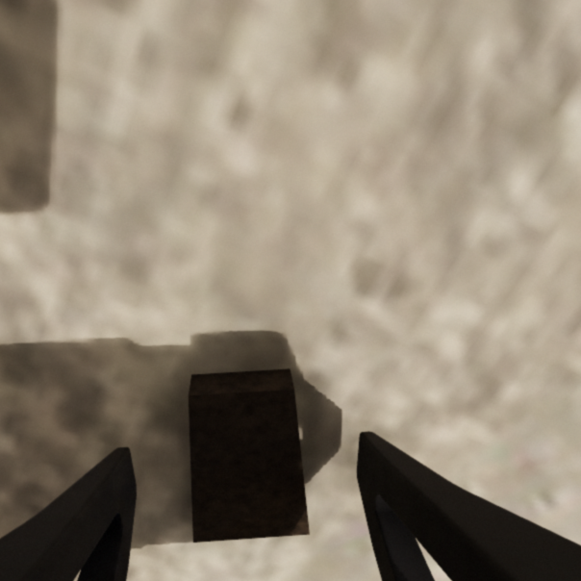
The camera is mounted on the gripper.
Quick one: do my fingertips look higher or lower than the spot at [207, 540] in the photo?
higher
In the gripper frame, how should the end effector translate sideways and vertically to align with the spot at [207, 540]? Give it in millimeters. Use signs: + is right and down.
[-12, 36]
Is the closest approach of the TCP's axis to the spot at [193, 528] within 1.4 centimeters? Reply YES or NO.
NO
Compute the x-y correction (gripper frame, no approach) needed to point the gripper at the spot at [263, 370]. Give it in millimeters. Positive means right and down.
[4, -20]
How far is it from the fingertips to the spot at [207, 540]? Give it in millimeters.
39
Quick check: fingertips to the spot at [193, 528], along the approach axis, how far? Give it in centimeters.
0.7
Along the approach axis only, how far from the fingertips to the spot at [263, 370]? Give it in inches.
0.3
